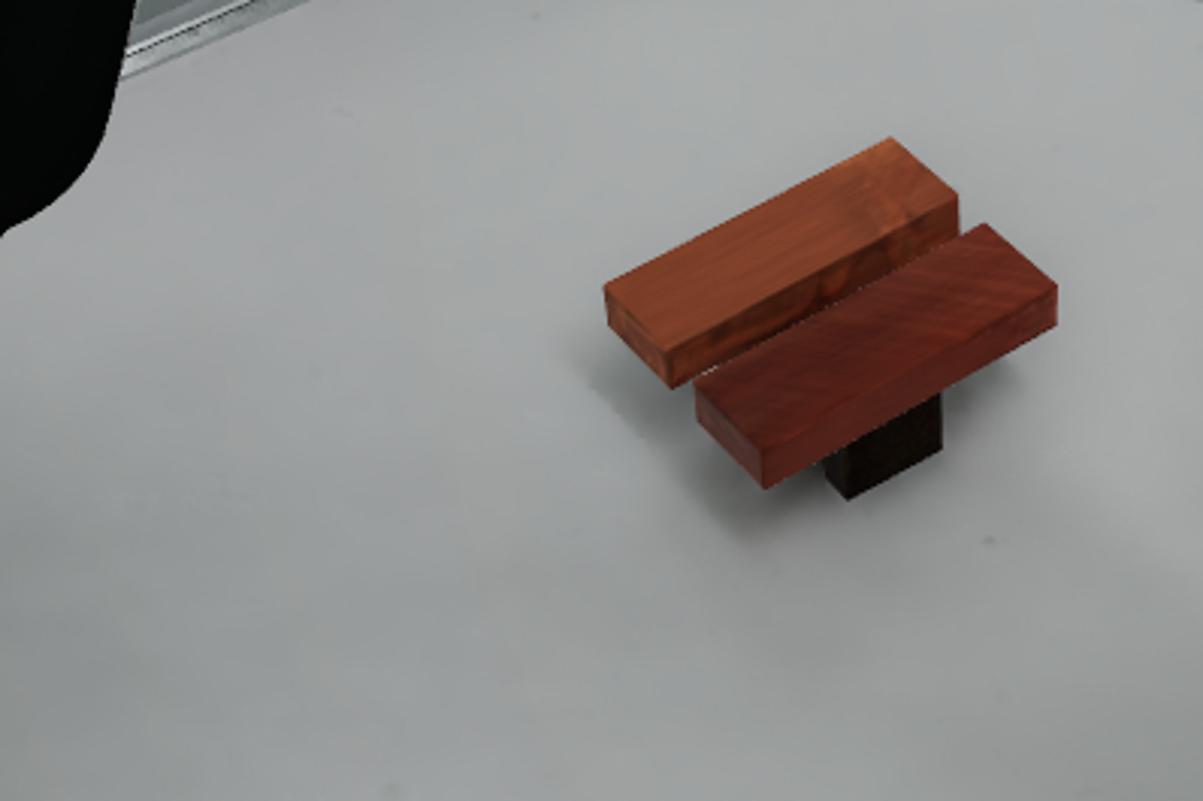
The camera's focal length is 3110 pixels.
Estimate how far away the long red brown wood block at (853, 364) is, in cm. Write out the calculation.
Physical span ~ 9.1 cm
Opposite edges: (716, 442), (1033, 263)
Apparent span = sqrt((1033 - 716)**2 + (442 - 263)**2) = 364 px
Distance = focal length * physical span / apparent span = 3110 * 9.1 / 364 = 77.8 cm
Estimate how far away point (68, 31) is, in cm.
34.8
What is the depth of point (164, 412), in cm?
79.8
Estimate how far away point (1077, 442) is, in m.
0.77
